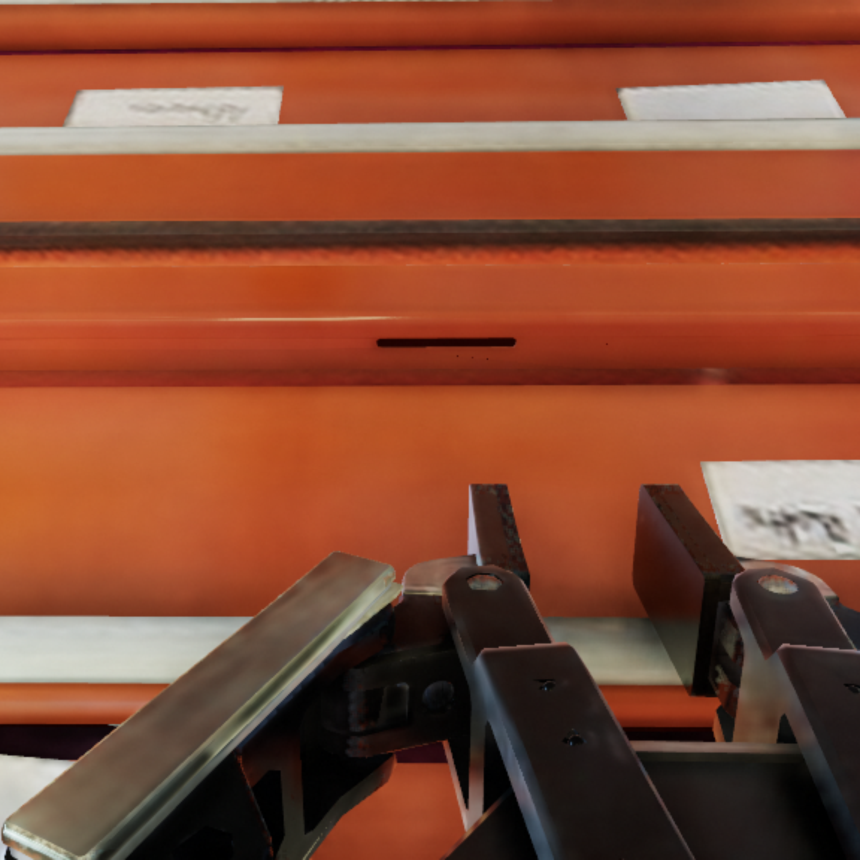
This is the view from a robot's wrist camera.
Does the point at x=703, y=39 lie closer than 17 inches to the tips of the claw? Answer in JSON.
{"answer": true}

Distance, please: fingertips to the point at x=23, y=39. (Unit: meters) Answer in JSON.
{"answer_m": 0.276}

